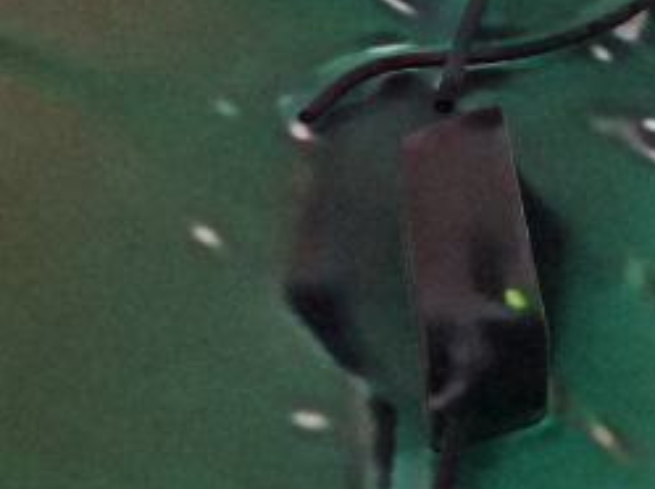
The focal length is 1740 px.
The estimated width of the black power adapter located at x=477, y=303 is 4.0 cm.
